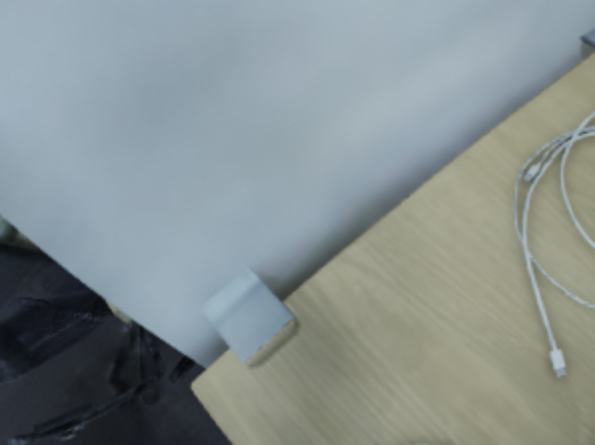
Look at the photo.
Find the real distance, not the image one, between the surface at column 30, row 318 and the white charger cable at column 558, row 362. Measure in centimetres.
Answer: ~56.1 centimetres
Estimate how far from the lens the white charger cable at column 558, row 362 is. Measure in centimetres.
Answer: ~31.3 centimetres
Say how far the surface at column 492, row 382 is from the surface at column 118, row 324. Measure in centimetres.
Answer: ~125.4 centimetres
Of the surface at column 118, row 324 and the surface at column 492, row 382, which one is farther from the camera?
Answer: The surface at column 118, row 324
